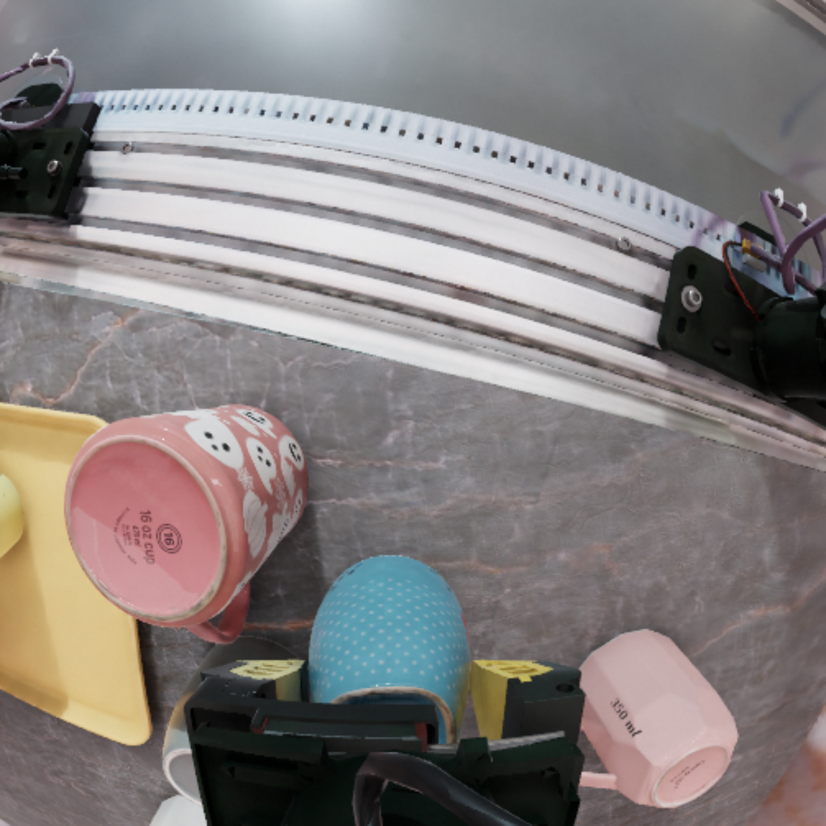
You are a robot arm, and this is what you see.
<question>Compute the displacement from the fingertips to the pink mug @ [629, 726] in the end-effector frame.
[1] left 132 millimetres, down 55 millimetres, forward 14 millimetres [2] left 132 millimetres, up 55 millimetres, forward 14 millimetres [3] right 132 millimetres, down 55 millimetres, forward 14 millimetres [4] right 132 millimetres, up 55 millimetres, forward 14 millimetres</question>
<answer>3</answer>
